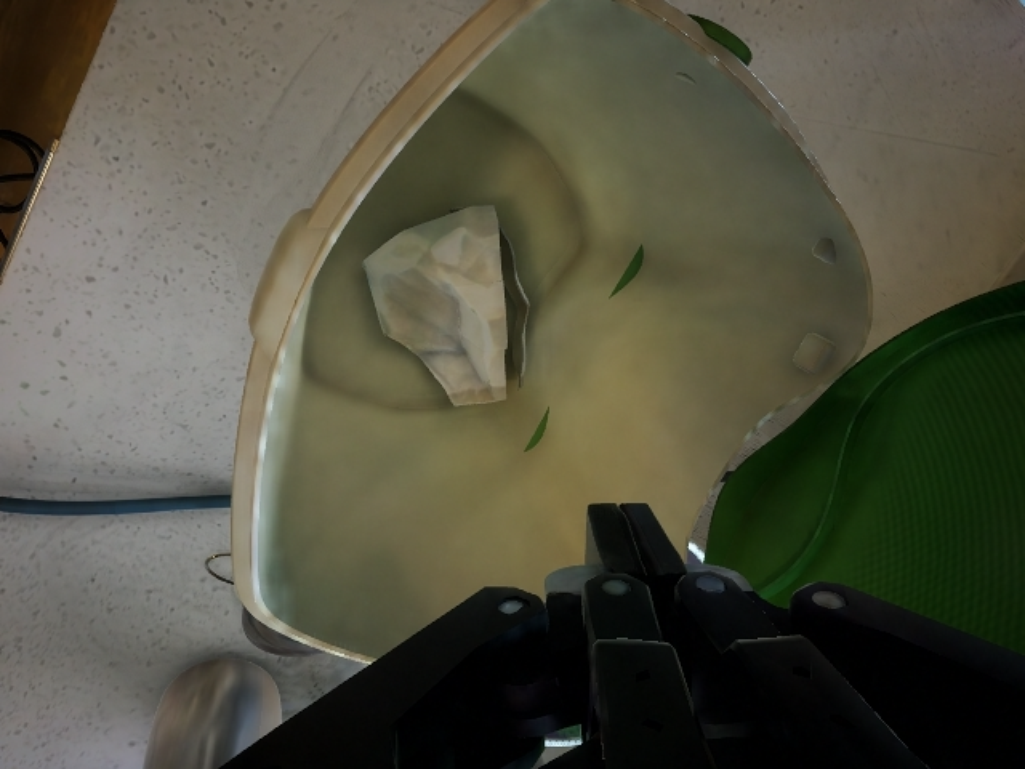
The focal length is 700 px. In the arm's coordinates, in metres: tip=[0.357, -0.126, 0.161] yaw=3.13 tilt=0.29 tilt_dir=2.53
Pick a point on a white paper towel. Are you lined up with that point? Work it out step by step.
White paper towel: at (430, 273)
Going straight down, the gripper lands at: (428, 278)
Offset right in the picture ≈ 0.001 m
Offset up in the picture ≈ 0.003 m
Picture right, in the arm's axes = (cos(yaw), sin(yaw)) = (cos(3.13), sin(3.13)) = (-1.000, 0.012)
Picture up, in the arm's axes = (-sin(yaw), cos(yaw)) = (-0.012, -1.000)
Move = offset right · picture right + offset up · picture up = 0.001 · (-1.000, 0.012) + 0.003 · (-0.012, -1.000) = (-0.001, -0.003) m
Target = tip + move = (0.357, -0.126) + (-0.001, -0.003) = (0.356, -0.129) m
Length of the move = √((-0.001)² + (-0.003)²) = 0.003 m
Lined up (within 0.02 m)? 0.003 < 0.02, so yes
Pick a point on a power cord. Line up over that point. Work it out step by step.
Power cord: at (69, 510)
Going straight down, the gripper lands at: (428, 278)
Offset right in the picture ≈ -0.214 m
Offset up in the picture ≈ -0.130 m
Picture right, in the arm's axes = (cos(yaw), sin(yaw)) = (cos(3.13), sin(3.13)) = (-1.000, 0.012)
Picture up, in the arm's axes = (-sin(yaw), cos(yaw)) = (-0.012, -1.000)
Move = offset right · picture right + offset up · picture up = -0.214 · (-1.000, 0.012) + (-0.130) · (-0.012, -1.000) = (0.216, 0.127) m
Target = tip + move = (0.357, -0.126) + (0.216, 0.127) = (0.573, 0.001) m
Length of the move = √(0.216² + 0.127²) = 0.251 m
Lined up to begin with (within 0.02 m)? 0.251 ≥ 0.02, so no
